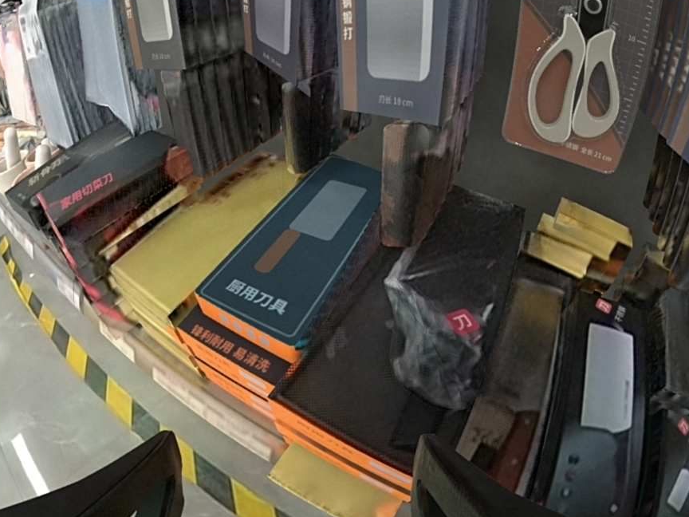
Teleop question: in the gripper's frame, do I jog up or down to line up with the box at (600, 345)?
Down.
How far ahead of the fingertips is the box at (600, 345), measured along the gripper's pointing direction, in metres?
About 0.194 metres.
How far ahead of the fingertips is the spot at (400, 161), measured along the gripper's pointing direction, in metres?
About 0.209 metres.
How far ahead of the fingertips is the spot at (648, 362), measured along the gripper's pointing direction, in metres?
About 0.157 metres.
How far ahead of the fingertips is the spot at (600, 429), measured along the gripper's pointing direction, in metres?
About 0.115 metres.
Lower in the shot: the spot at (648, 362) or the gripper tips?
The gripper tips.
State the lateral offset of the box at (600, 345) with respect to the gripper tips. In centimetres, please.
Right by 32.5 centimetres.
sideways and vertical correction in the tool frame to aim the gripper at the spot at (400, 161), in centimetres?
Right by 7.5 centimetres, up by 6.5 centimetres.
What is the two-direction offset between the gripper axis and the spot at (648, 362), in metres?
Right by 0.388 metres, down by 0.135 metres.
